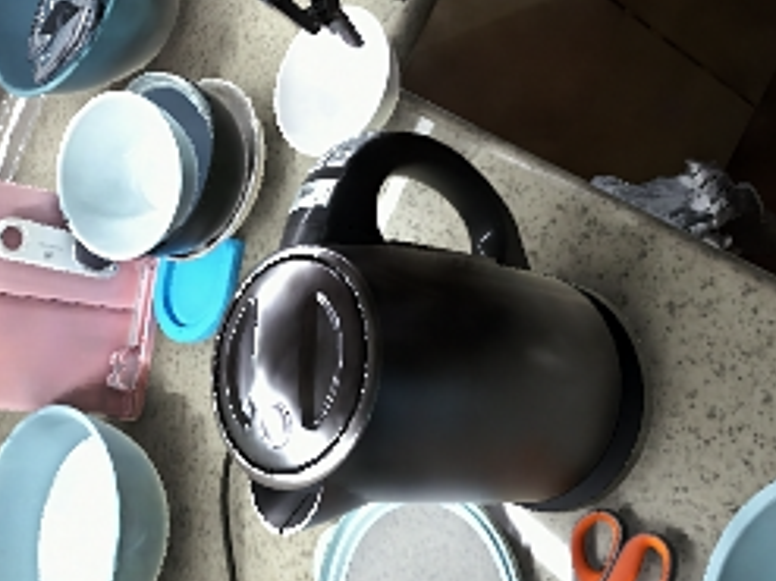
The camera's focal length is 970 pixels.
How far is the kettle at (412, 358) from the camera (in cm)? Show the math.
Real size ≈ 21.1 cm
Endpoints: (384, 129), (431, 505)
Apparent size = √((431 − 384)² + (505 − 129)²) = 379 px
Depth = focal length × real size / apparent size = 970 × 21.1 / 379 = 54.0 cm
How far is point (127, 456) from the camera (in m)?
0.82
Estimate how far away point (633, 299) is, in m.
0.65
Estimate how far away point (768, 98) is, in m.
1.53
